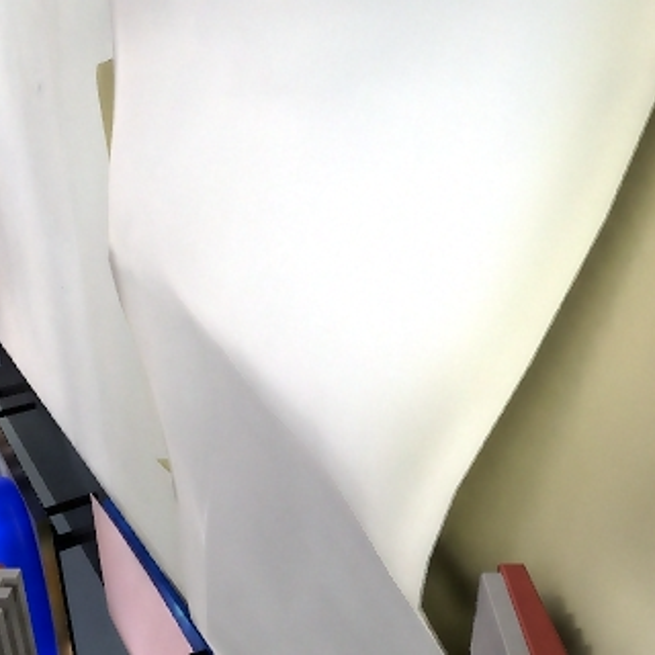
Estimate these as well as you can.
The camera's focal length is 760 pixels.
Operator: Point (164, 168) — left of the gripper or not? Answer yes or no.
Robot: Yes
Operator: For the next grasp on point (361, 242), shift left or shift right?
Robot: right
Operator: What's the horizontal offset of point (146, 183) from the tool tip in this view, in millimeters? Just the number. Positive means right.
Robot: -59
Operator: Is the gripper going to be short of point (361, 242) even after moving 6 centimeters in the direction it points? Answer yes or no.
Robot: Yes
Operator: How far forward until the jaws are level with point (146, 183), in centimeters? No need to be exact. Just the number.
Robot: 25
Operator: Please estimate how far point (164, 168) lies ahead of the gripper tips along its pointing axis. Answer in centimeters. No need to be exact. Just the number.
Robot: 23
